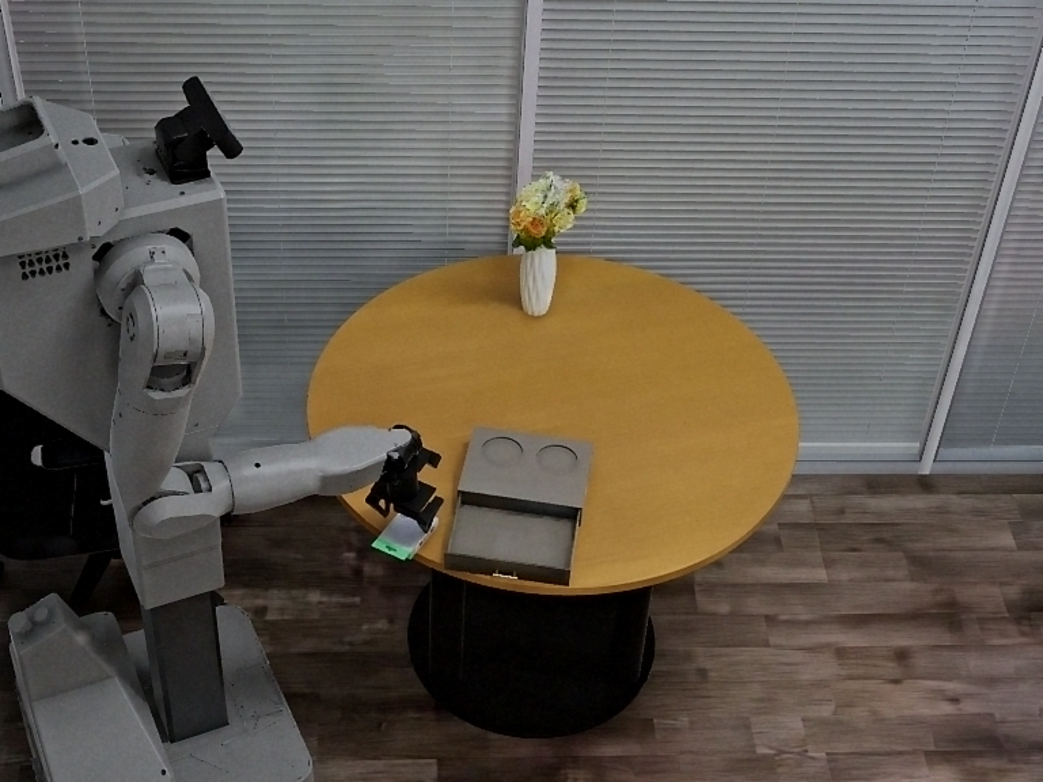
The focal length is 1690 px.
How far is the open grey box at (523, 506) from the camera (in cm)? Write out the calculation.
True size ≈ 24.1 cm
Edge pixels: (457, 495), (582, 516)
Size in pixels = √((582 - 457)² + (516 - 495)²) = 127 px
Distance from the camera = focal length · true size / size in pixels = 1690 · 24.1 / 127 = 320.7 cm
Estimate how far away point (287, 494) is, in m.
2.87
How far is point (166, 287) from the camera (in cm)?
248.8
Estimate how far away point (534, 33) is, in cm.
350.2
